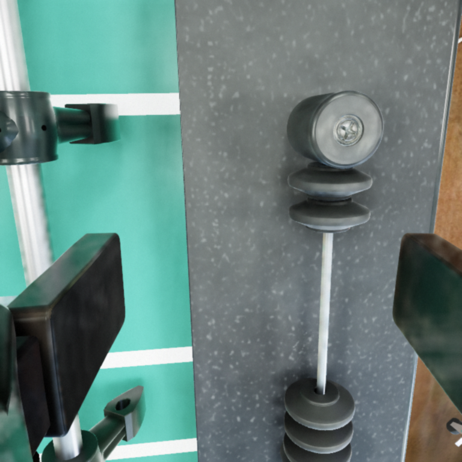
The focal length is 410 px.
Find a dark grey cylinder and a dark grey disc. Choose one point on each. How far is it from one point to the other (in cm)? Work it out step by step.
Dark grey cylinder: at (338, 127), depth ≈ 14.0 cm
Dark grey disc: at (317, 209), depth ≈ 15.3 cm
Offset in the image plane ≈ 2.8 cm
Depth offset = 15.3 − 14.0 = 1.3 cm
Straight-line distance = √(offset in the image plane² + depth offset²) = √(2.8² + 1.3²) = 3.1 cm
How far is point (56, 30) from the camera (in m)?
0.25
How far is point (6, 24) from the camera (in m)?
0.18
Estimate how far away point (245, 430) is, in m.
0.21
